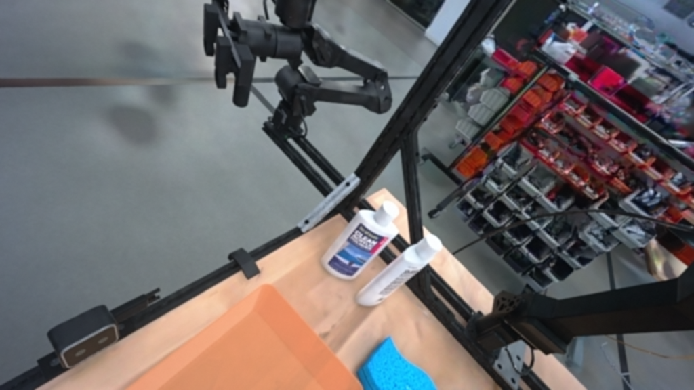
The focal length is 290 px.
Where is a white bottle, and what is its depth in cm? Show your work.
Location: (348, 248)
Endpoints: (342, 232), (374, 258)
Apparent span = √((374 − 342)² + (258 − 232)²) = 41 px
Physical span ≈ 6.9 cm
Distance = focal length × physical span / apparent span = 290 × 6.9 / 41 = 48.8 cm
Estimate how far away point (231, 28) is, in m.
0.506
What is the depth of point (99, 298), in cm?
102.7
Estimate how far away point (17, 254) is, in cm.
100.4
